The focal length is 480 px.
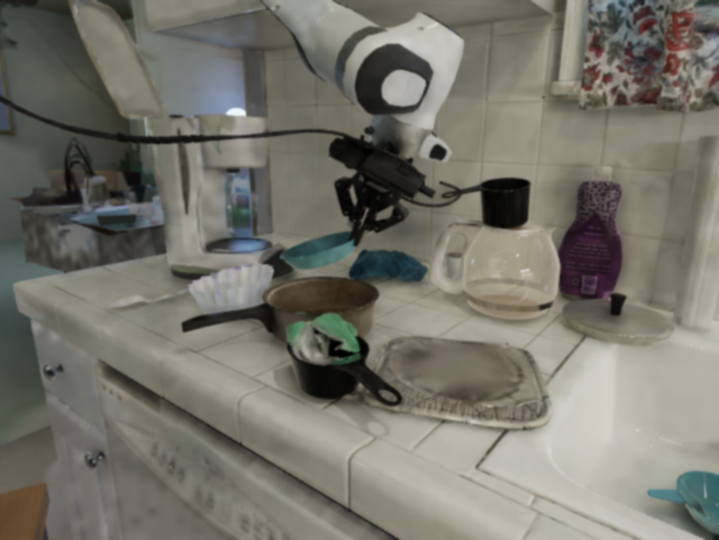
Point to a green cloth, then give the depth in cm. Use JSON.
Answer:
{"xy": [298, 338], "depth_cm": 53.0}

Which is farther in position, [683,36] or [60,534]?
[60,534]

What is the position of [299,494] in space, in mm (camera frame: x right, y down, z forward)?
(-59, 221, 476)

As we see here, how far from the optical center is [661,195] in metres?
0.759

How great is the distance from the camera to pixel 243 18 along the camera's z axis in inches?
35.62

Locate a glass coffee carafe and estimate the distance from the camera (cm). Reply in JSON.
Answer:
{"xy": [519, 258], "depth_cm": 69.8}

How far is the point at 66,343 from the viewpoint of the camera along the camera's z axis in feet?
2.746

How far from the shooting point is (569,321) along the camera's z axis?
0.699m

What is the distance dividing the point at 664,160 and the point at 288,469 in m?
0.725

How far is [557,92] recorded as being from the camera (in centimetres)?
80.4

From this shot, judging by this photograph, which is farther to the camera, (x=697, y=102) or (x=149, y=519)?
(x=149, y=519)

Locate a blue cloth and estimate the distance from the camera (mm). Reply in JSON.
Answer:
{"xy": [379, 258], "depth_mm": 952}

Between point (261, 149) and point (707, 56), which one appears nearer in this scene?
point (707, 56)

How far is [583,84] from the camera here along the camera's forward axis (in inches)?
30.06

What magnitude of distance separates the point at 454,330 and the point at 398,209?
0.207 meters

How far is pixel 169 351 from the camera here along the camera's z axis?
63.5 cm

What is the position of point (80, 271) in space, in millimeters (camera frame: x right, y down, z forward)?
(-558, 3, 994)

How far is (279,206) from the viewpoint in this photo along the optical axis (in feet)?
4.430

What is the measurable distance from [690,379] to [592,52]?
1.727 feet

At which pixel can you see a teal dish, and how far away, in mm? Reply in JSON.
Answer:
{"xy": [315, 255], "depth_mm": 773}

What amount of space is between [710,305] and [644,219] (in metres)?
0.173

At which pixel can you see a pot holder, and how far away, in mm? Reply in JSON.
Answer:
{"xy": [483, 378], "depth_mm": 542}
